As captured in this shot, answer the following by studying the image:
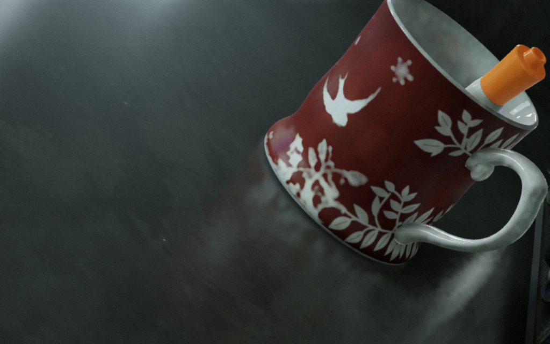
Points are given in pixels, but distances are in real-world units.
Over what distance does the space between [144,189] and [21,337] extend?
140 millimetres

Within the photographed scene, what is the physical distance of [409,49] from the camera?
0.66 metres

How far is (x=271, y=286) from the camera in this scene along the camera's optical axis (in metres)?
0.61

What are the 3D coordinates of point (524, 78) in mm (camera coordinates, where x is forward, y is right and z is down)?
(643, 107, -40)

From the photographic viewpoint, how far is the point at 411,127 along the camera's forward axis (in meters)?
0.66

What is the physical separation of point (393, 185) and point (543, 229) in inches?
8.16

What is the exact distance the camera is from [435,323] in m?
0.69

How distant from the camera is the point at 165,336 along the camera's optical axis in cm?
52.3

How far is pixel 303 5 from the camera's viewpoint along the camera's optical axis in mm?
922

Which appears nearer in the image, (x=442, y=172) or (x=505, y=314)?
(x=442, y=172)

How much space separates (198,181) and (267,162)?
7.1 cm

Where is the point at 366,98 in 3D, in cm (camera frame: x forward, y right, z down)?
(67.0, 4.1, -3.3)

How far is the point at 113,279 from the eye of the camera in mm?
529

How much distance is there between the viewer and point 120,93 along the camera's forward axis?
649 millimetres

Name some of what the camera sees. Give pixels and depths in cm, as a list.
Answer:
- red cup (367,191): 67.7 cm

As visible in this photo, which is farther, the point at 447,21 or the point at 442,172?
the point at 447,21

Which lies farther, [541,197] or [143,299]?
[541,197]

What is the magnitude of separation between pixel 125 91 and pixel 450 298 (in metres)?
0.19
